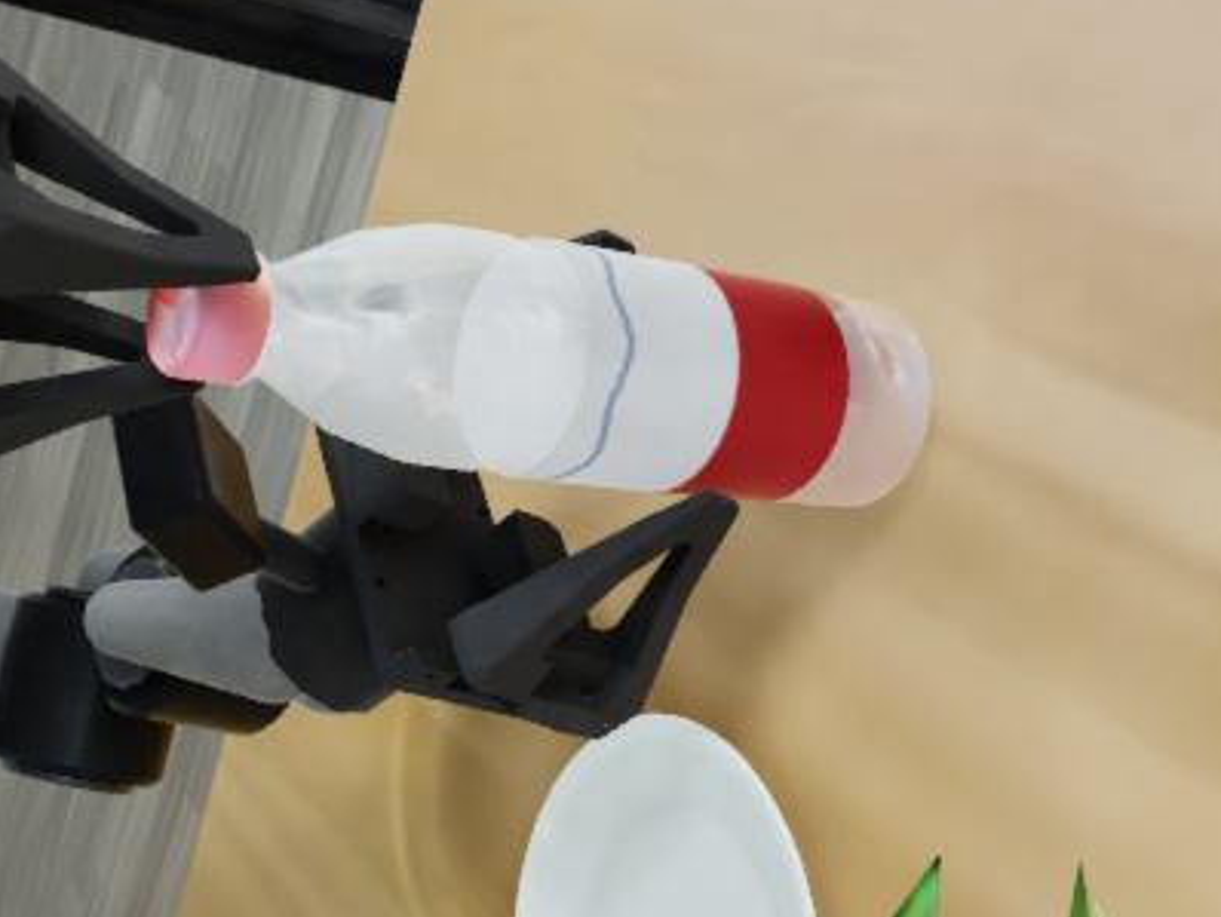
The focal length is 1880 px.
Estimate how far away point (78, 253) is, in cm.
37.8
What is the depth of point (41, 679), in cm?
62.2
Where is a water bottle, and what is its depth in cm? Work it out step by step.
Location: (688, 369)
Edges: (573, 484), (605, 248)
Apparent size = sqrt((605 - 573)**2 + (484 - 248)**2) = 238 px
Physical size ~ 6.1 cm
Distance from the camera = focal length * physical size / apparent size = 1880 * 6.1 / 238 = 48.2 cm
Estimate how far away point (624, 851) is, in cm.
61.2
